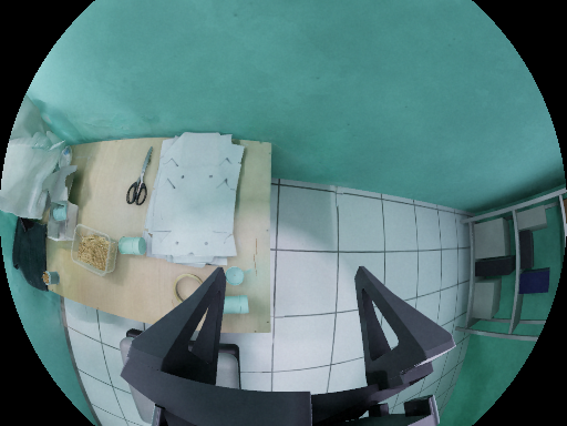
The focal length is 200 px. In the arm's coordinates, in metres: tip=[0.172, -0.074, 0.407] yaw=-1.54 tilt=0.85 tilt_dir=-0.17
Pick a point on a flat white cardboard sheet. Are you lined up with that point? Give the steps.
Flat white cardboard sheet: pixel (188, 214)
Going straight down, the gripper lands at: (252, 260)
Error right in the image ≈ -0.178 m
Error up in the image ≈ 0.113 m
Image right, in the arm's axes = (cos(yaw), sin(yaw)) = (cos(-1.54), sin(-1.54)) = (0.031, -1.000)
Image up, in the arm's axes = (-sin(yaw), cos(yaw)) = (1.000, 0.031)
Move = error right * image right + error up * image up = -0.178 * (0.031, -1.000) + 0.113 * (1.000, 0.031) = (0.107, 0.182) m
Goal = tip + move = (0.172, -0.074) + (0.107, 0.182) = (0.279, 0.108) m
Length of the move = sqrt(0.107^2 + 0.182^2) = 0.211 m
Lined up (within 0.02 m)? 0.211 >= 0.02, so no
